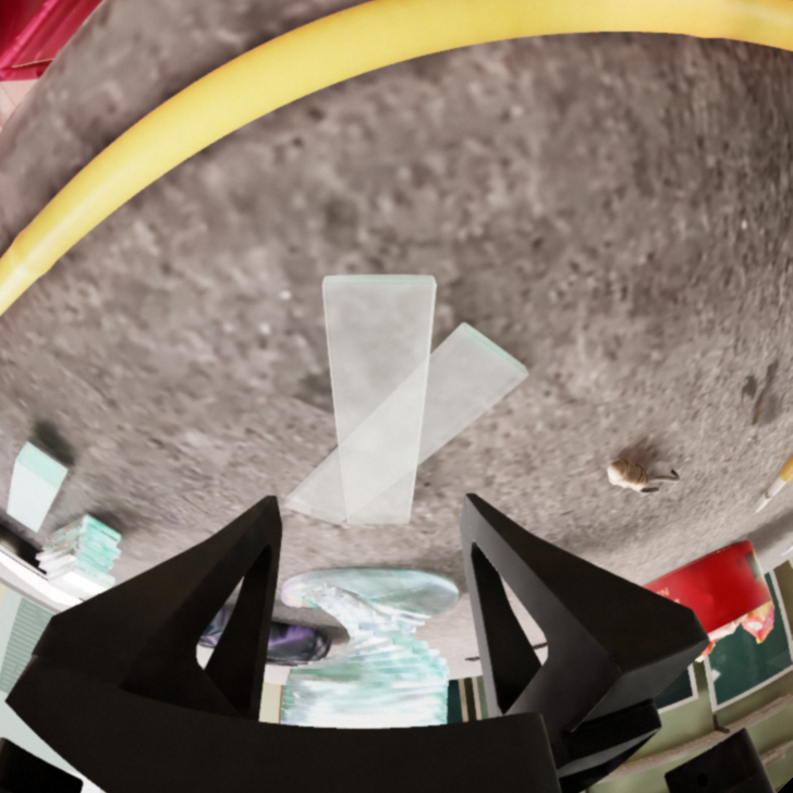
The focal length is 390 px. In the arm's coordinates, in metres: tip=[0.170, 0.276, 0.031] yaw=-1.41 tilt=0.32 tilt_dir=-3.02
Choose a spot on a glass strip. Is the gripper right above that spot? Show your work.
Glass strip: at (389, 349)
Spot straight below the gripper: (371, 443)
Offset right in the picture ≈ 0.005 m
Offset up in the picture ≈ 0.040 m
Picture right, in the arm's axes = (cos(yaw), sin(yaw)) = (cos(-1.41), sin(-1.41)) = (0.160, -0.987)
Picture up, in the arm's axes = (-sin(yaw), cos(yaw)) = (0.987, 0.160)
Move = offset right · picture right + offset up · picture up = 0.005 · (0.160, -0.987) + 0.040 · (0.987, 0.160) = (0.040, 0.001) m
Target = tip + move = (0.170, 0.276) + (0.040, 0.001) = (0.210, 0.277) m
Distance to move = √(0.040² + 0.001²) = 0.040 m
Lined up (within 0.02 m)? 0.040 ≥ 0.02, so no
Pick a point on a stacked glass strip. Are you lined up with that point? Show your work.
Stacked glass strip: at (87, 584)
Spot straight below the gripper: (371, 443)
Offset right in the picture ≈ -0.196 m
Offset up in the picture ≈ -0.130 m
Picture right, in the arm's axes = (cos(yaw), sin(yaw)) = (cos(-1.41), sin(-1.41)) = (0.160, -0.987)
Picture up, in the arm's axes = (-sin(yaw), cos(yaw)) = (0.987, 0.160)
Move = offset right · picture right + offset up · picture up = -0.196 · (0.160, -0.987) + (-0.130) · (0.987, 0.160) = (-0.160, 0.173) m
Target = tip + move = (0.170, 0.276) + (-0.160, 0.173) = (0.010, 0.449) m
Distance to move = √((-0.160)² + 0.173²) = 0.236 m
Lined up (within 0.02 m)? 0.236 ≥ 0.02, so no
